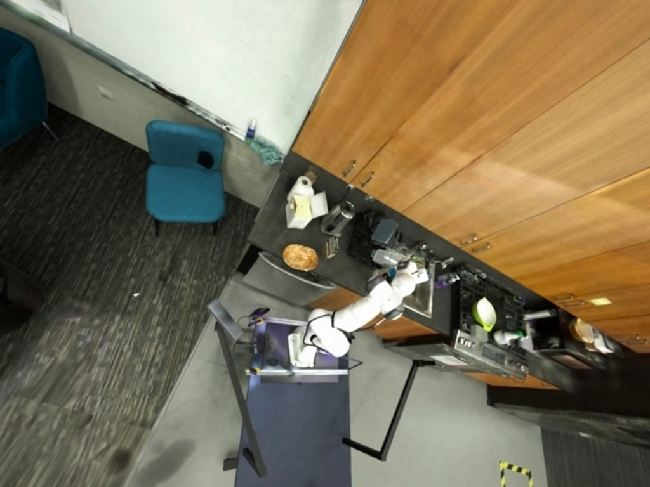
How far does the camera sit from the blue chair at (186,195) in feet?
6.5
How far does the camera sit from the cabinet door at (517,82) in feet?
2.9
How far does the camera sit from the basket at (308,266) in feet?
5.6
